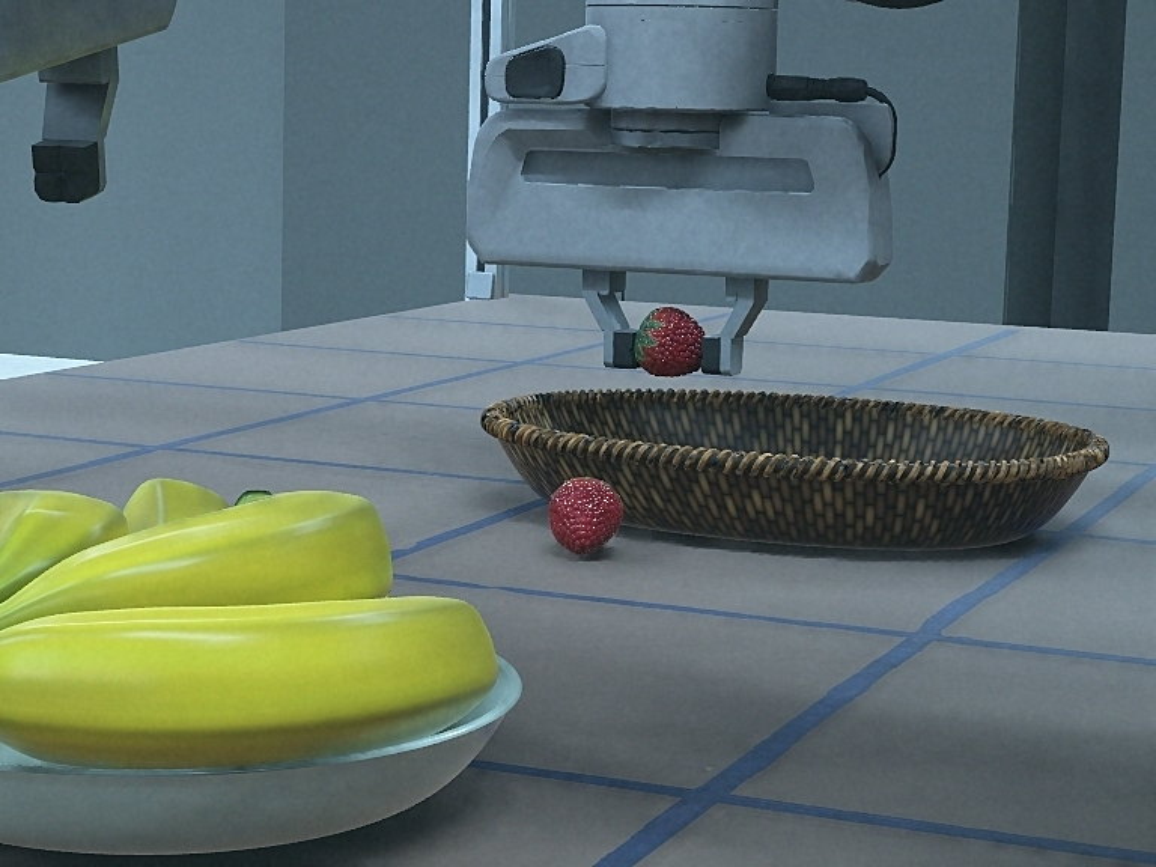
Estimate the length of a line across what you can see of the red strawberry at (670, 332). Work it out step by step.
Real span ≈ 3.2 cm
Edges: (667, 376), (672, 307)
Span in pixels = √((672 − 667)² + (376 − 307)²) = 69 px
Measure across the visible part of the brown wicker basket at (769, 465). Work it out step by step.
Real span ≈ 25.6 cm
Edges: (502, 449), (1077, 488)
Span in pixels = √((1077 − 502)² + (488 − 449)²) = 576 px
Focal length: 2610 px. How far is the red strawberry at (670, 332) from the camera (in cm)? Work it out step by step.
Depth = focal length × real span / span in pixels = 2610 × 3.2 / 69 = 121.0 cm
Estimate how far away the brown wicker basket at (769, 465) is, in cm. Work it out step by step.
Depth = focal length × real span / span in pixels = 2610 × 25.6 / 576 = 116.0 cm
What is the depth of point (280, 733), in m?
0.630
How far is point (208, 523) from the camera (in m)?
0.676
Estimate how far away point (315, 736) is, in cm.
63.7
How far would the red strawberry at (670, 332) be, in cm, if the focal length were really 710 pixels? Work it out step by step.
Depth = focal length × real span / span in pixels = 710 × 3.2 / 69 = 32.9 cm
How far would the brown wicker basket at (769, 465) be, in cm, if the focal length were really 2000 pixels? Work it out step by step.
Depth = focal length × real span / span in pixels = 2000 × 25.6 / 576 = 88.9 cm
